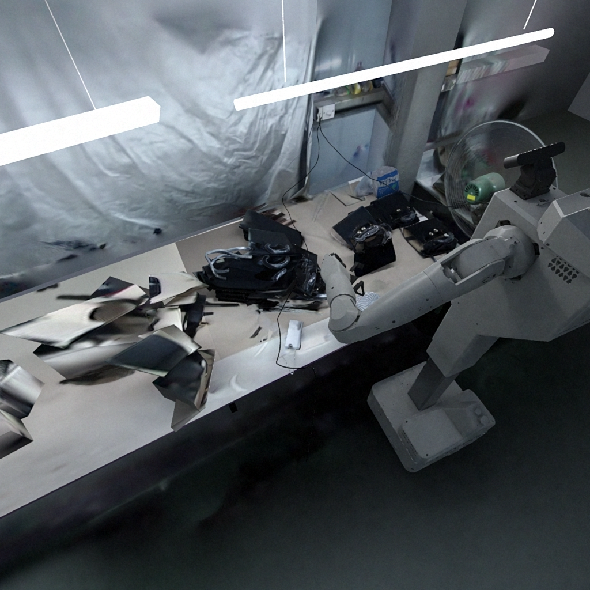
Q: Find the distance between the white power bank at (291, 344) and the camera.
A: about 5.6 feet
Q: Determine the additional camera distance of the black handbag at (367, 252) over point (151, 23).
A: about 1.6 feet
Q: Need depth of point (44, 22) from the camera.
A: about 4.3 feet
Q: Which lies at a shorter distance from the camera: point (204, 297) or point (258, 172)?
A: point (204, 297)
Q: depth check: point (17, 415) beyond point (379, 272)? Return a boolean.
A: false
Q: dist the black handbag at (367, 252) to the white power bank at (291, 344)?
A: about 2.3 feet
Q: How far back from the lens is point (265, 76)?
A: about 6.0 feet
